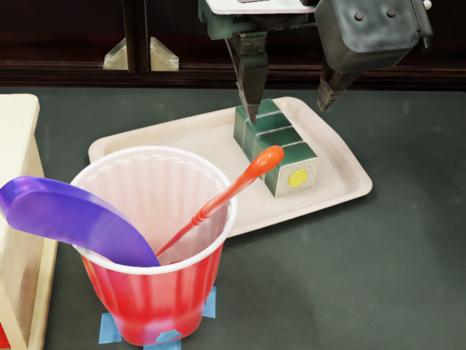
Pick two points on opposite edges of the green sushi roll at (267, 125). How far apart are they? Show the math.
True span ≈ 4.7 cm
Edge pixels: (242, 147), (282, 113)
Span in pixels = sqrt((282 - 242)^2 + (147 - 113)^2) = 52 px
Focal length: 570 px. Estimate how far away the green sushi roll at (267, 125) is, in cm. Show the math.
Depth = focal length * true span / span in pixels = 570 * 4.7 / 52 = 51.5 cm
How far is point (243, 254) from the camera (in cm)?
44.6
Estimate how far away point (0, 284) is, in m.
0.320
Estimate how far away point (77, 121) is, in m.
0.553
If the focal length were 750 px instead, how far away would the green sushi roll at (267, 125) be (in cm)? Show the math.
Depth = focal length * true span / span in pixels = 750 * 4.7 / 52 = 67.8 cm
